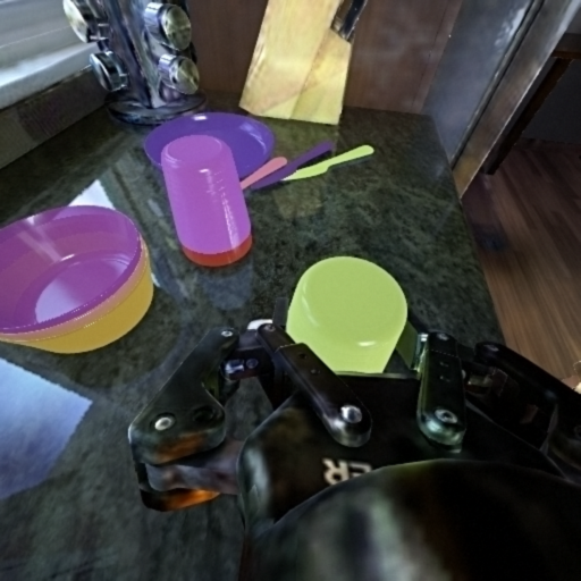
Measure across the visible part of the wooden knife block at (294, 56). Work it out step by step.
Actual size ~ 15.0 cm
Endpoints: (254, 50), (349, 66)
Size in pixels = sqrt((349 - 254)**2 + (66 - 50)**2) = 96 px
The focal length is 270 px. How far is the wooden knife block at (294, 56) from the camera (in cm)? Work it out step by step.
Depth = focal length * actual size / size in pixels = 270 * 15.0 / 96 = 42.2 cm
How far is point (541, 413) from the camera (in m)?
0.097
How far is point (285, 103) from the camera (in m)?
0.468
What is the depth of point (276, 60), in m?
0.423
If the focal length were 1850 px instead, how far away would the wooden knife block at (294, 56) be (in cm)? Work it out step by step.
Depth = focal length * actual size / size in pixels = 1850 * 15.0 / 96 = 289.1 cm
